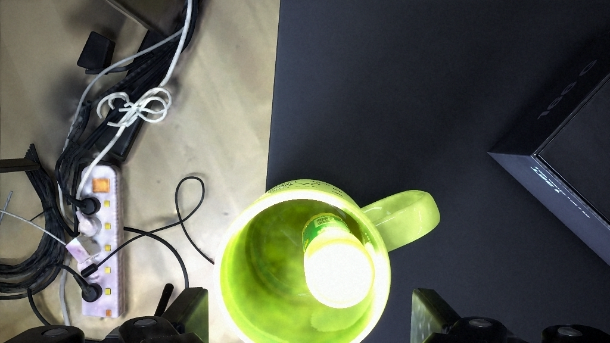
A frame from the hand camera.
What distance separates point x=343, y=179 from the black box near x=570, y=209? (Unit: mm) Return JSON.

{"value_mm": 134}

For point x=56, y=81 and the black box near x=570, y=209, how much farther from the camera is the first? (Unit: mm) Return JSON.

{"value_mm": 786}

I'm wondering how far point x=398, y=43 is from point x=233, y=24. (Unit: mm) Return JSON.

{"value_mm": 783}

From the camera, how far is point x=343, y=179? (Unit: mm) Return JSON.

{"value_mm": 367}

